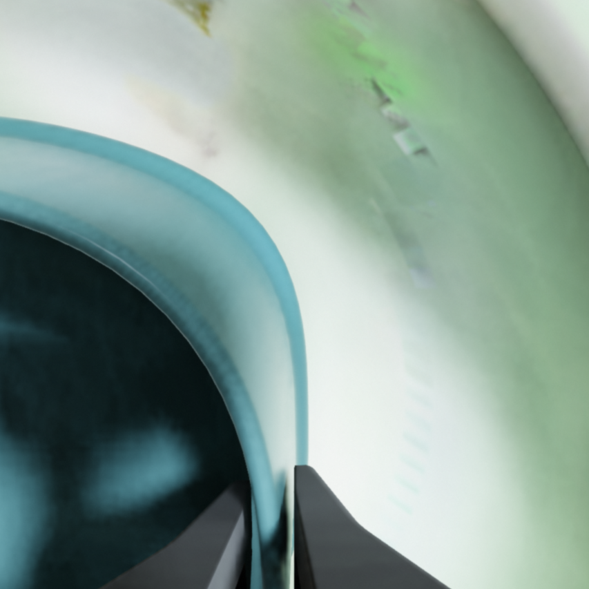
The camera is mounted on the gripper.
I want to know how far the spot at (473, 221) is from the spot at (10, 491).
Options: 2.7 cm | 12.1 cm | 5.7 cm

12.1 cm

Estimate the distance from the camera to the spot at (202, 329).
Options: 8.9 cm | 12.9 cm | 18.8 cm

8.9 cm

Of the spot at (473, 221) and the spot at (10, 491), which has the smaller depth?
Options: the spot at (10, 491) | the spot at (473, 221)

the spot at (473, 221)

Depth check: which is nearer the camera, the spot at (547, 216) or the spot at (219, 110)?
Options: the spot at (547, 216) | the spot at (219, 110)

the spot at (547, 216)

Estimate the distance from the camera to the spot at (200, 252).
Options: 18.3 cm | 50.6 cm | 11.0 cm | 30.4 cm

11.0 cm

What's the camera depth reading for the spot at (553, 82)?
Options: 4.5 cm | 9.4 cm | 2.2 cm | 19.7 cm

9.4 cm

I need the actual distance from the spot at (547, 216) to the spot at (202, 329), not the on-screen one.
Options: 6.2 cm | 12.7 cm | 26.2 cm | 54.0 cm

6.2 cm

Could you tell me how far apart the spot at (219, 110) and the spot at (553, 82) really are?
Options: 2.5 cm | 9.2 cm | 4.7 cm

9.2 cm

